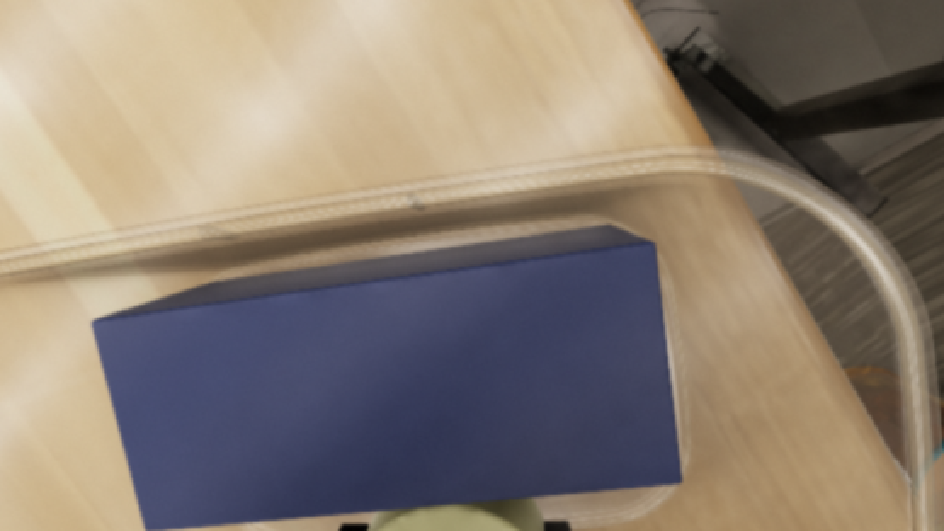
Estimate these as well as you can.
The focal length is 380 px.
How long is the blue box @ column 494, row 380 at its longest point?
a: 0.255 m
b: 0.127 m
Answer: b: 0.127 m
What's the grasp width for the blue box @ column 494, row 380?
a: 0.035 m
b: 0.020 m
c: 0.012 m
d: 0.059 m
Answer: d: 0.059 m
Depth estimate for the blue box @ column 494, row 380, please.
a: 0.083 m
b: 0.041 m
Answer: a: 0.083 m
